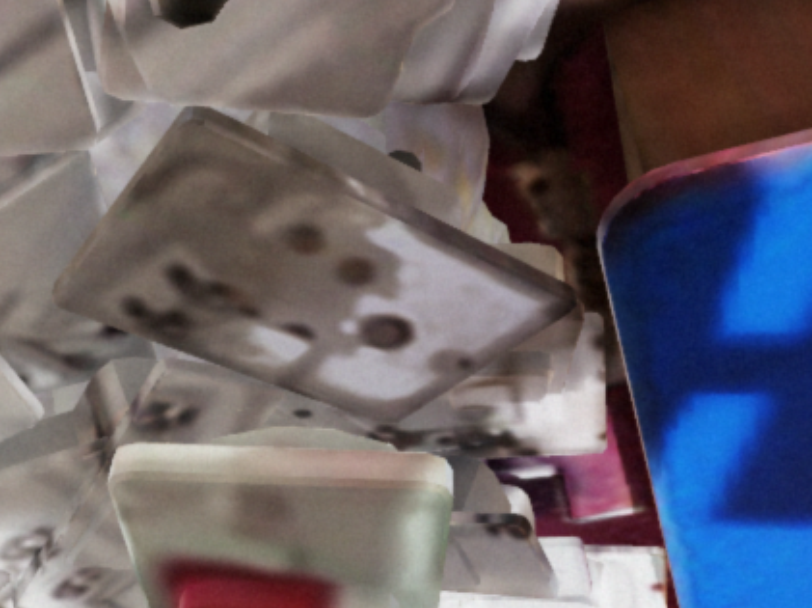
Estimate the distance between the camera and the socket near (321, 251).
The image puts the socket near (321, 251) at a depth of 12.7 cm.
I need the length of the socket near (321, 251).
The true length of the socket near (321, 251), not its pixel size, is 5.7 cm.
